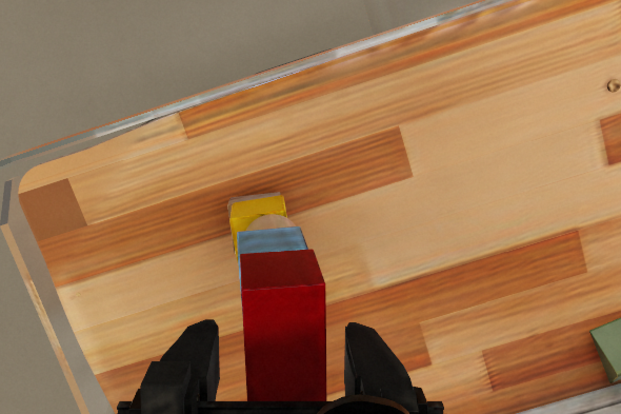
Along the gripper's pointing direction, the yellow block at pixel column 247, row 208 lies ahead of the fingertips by 9 centimetres.
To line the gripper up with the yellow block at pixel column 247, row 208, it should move 2 centimetres left and 3 centimetres up.
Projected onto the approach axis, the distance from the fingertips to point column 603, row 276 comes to 12 centimetres.
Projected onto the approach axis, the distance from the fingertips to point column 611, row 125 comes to 12 centimetres.
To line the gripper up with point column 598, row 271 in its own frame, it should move 19 centimetres right and 2 centimetres down.
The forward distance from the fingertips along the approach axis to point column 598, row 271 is 12 centimetres.
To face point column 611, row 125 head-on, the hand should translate 19 centimetres right and 7 centimetres up.
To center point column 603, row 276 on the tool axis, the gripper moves 19 centimetres right and 2 centimetres down.
